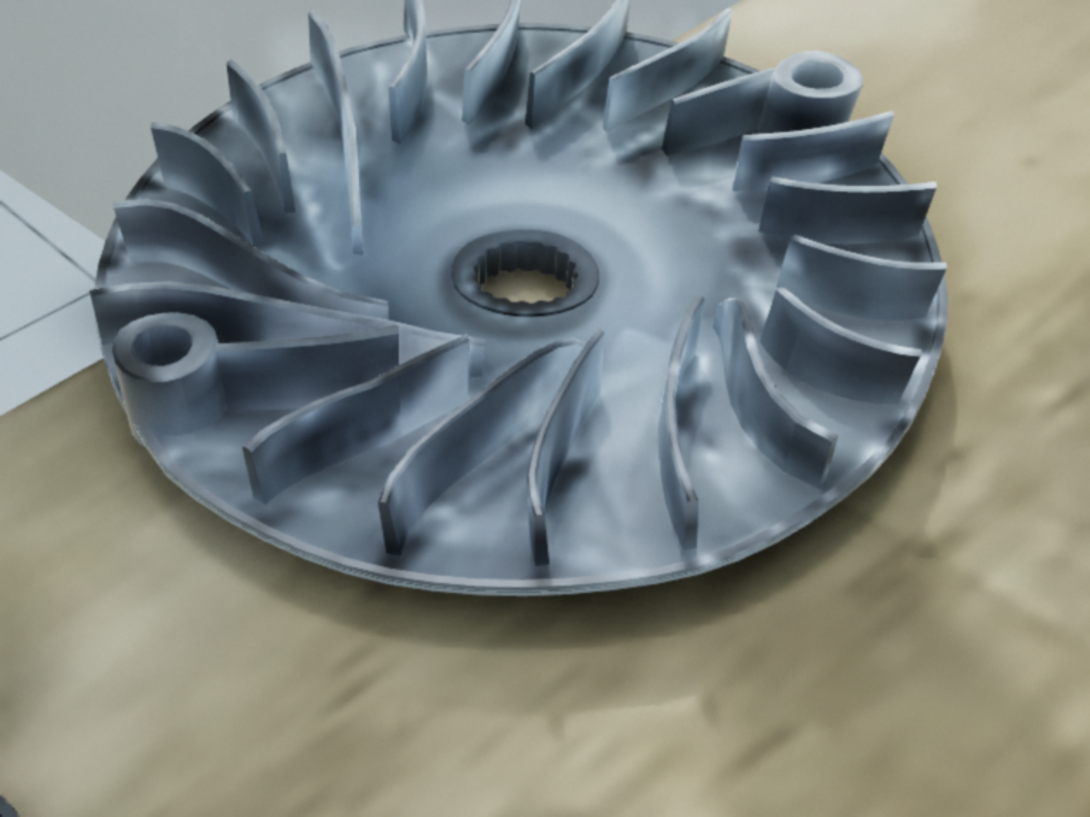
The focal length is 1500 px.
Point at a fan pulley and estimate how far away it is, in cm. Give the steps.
Pixel: (237, 268)
Edges: (90, 297), (947, 297)
Span in the image = 947 - 90 = 857 px
Real span ~ 11.7 cm
Depth = focal length * real span / span in the image = 1500 * 11.7 / 857 = 20.5 cm
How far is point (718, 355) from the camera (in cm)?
21.0
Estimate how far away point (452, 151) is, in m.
0.24
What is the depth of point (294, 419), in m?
0.18
